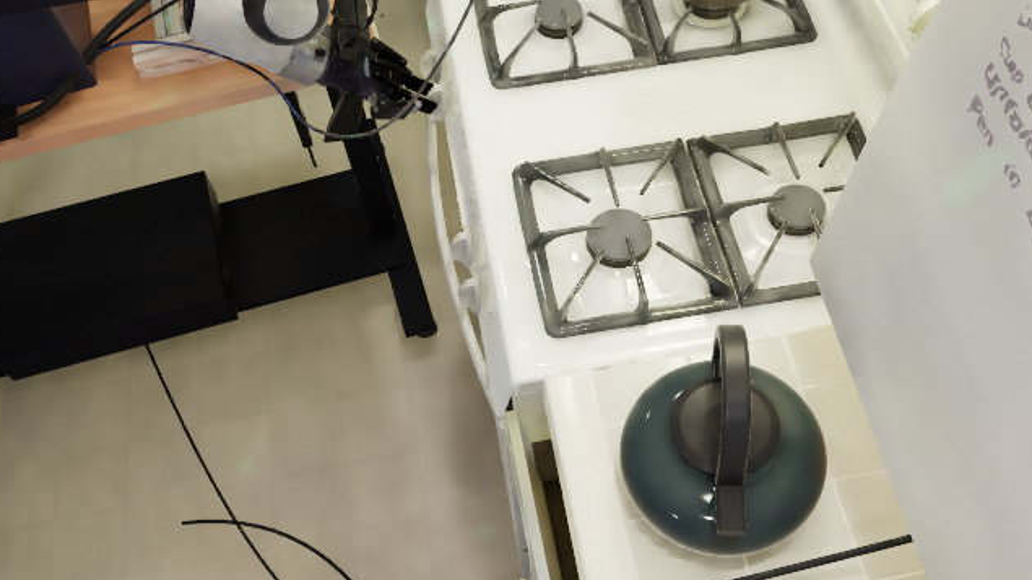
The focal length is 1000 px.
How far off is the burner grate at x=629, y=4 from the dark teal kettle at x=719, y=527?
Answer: 83.1 centimeters
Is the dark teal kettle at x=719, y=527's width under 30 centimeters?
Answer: Yes
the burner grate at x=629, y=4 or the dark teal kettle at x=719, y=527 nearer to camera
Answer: The dark teal kettle
